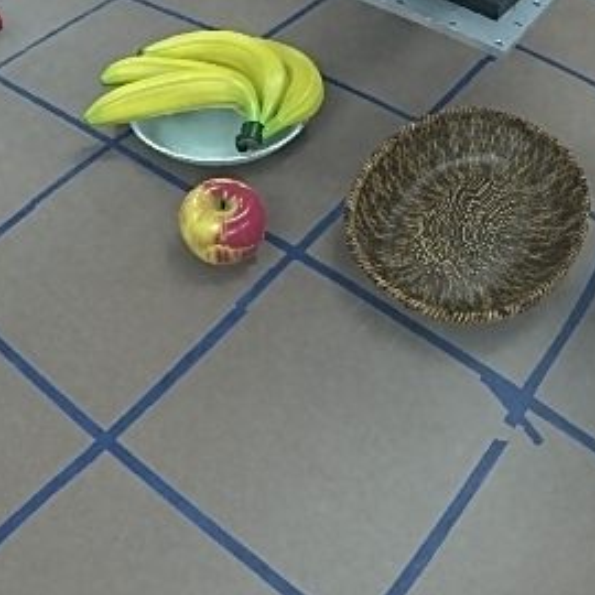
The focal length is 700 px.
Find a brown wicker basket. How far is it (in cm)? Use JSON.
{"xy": [481, 252], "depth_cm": 61.5}
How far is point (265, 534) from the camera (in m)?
0.476
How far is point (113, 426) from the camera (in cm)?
53.7
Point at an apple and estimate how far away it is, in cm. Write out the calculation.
Position in the image: (236, 219)
Opposite edges: (179, 221), (266, 221)
Apparent size = 266 - 179 = 87 px
Real size ≈ 7.5 cm
Depth = focal length × real size / apparent size = 700 × 7.5 / 87 = 60.3 cm
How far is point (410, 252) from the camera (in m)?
0.620
